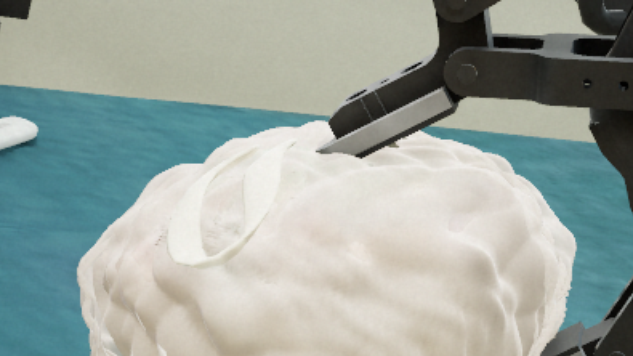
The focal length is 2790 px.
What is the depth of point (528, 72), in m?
0.693
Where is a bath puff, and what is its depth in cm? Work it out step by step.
Position in the image: (245, 326)
Edges: (77, 268), (565, 315)
Apparent span = √((565 − 77)² + (315 − 268)²) = 490 px
Actual span ≈ 12.6 cm
Distance from the camera = focal length × actual span / apparent span = 2790 × 12.6 / 490 = 71.7 cm
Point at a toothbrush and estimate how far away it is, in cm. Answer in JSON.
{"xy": [20, 127], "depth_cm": 108.0}
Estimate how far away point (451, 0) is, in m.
0.689
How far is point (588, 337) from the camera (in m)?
0.719
